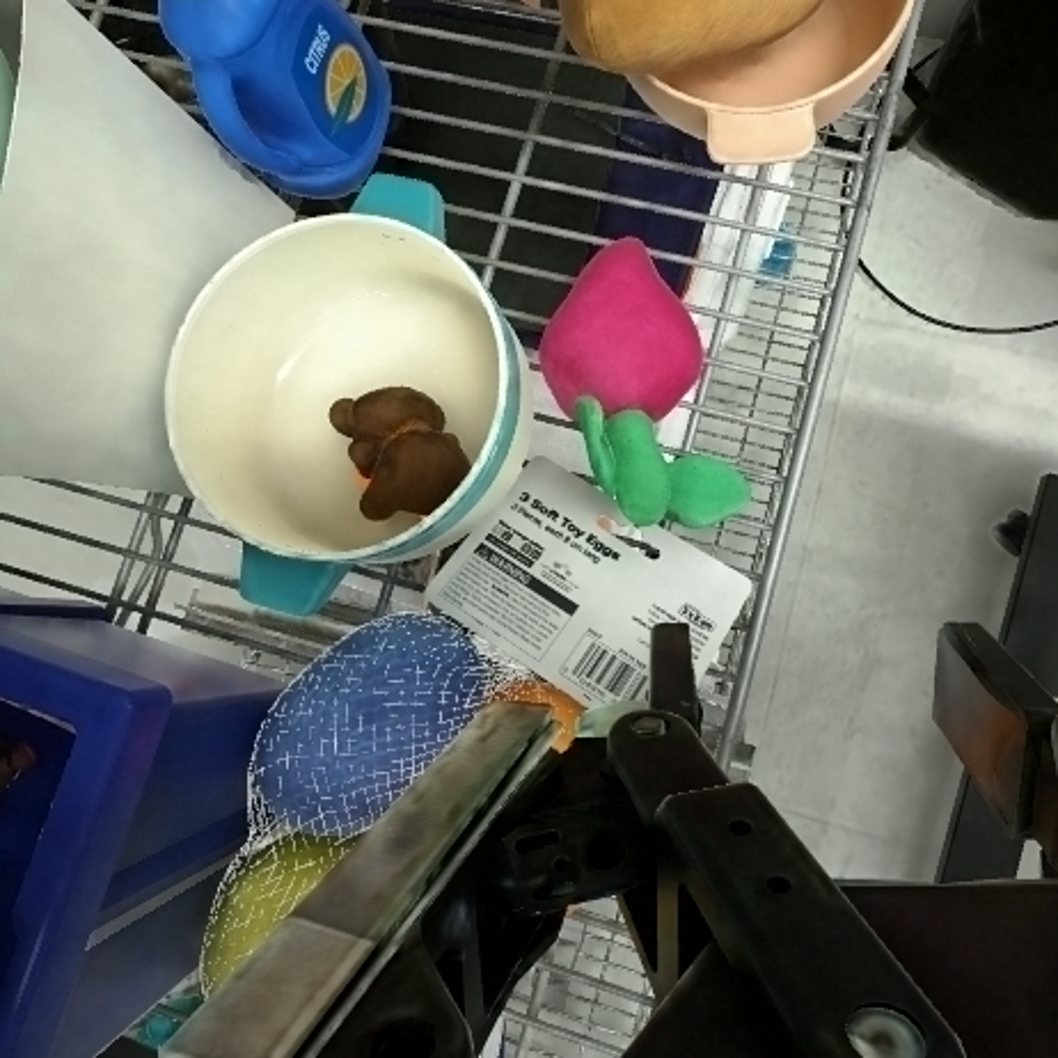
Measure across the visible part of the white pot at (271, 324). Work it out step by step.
True size: about 12.7 cm
Opposite edges: (185, 481), (501, 311)
Size in the image = sqrt((501 - 185)^2 + (481 - 311)^2) = 359 px
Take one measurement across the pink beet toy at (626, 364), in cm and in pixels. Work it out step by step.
True size: about 10.4 cm
Opposite edges: (581, 274), (707, 526)
Size in the image = sqrt((707 - 581)^2 + (526 - 274)^2) = 282 px
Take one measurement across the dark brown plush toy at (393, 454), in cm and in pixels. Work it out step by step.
True size: about 4.2 cm
Opposite edges: (355, 468), (453, 434)
Size in the image = sqrt((453 - 355)^2 + (468 - 434)^2) = 104 px
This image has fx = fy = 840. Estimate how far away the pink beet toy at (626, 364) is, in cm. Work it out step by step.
Depth = focal length * true size / size in the image = 840 * 10.4 / 282 = 31.0 cm
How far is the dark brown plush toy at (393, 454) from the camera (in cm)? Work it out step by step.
Depth = focal length * true size / size in the image = 840 * 4.2 / 104 = 33.9 cm
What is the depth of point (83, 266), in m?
0.258
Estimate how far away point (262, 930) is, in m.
0.267
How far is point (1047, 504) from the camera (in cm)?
93.9
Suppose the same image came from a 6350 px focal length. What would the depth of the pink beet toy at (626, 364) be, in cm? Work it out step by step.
Depth = focal length * true size / size in the image = 6350 * 10.4 / 282 = 234.2 cm
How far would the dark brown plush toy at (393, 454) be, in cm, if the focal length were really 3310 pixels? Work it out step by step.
Depth = focal length * true size / size in the image = 3310 * 4.2 / 104 = 133.7 cm
